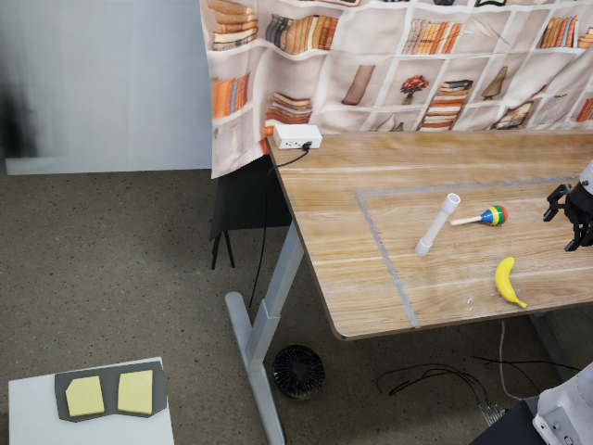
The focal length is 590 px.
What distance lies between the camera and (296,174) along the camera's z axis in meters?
1.76

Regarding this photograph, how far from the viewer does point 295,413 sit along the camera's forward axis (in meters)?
2.20

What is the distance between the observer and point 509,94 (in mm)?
2056

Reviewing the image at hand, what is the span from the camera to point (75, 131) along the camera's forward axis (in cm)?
253.5

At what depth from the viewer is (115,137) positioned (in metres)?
2.62

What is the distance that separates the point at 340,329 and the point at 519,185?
0.93m

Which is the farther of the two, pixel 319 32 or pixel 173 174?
pixel 173 174

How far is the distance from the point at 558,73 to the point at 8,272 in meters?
2.17

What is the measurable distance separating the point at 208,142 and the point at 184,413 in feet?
4.17

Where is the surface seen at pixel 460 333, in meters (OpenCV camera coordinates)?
(0.735, 0.495, 2.635)

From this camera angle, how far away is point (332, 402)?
7.426ft

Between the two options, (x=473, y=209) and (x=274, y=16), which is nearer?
(x=274, y=16)

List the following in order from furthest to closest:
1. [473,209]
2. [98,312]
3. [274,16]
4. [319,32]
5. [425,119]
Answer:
[98,312] → [425,119] → [473,209] → [319,32] → [274,16]

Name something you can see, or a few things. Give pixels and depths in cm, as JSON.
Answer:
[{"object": "dark grey panel", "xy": [98, 386], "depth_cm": 174.7}, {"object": "white pipe", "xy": [437, 222], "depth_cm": 156.6}, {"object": "colorful maraca", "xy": [497, 216], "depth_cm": 178.4}, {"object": "floor fan", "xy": [300, 385], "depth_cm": 222.0}, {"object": "white box", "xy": [282, 138], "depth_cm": 178.5}, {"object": "yellow toy banana", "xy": [501, 275], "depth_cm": 164.1}]

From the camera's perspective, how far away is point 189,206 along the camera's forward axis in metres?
2.75

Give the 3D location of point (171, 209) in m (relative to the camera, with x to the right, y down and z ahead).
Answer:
(-0.572, -0.057, 2.706)

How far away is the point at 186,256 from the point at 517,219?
1370 millimetres

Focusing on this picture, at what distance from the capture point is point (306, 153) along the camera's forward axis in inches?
71.43
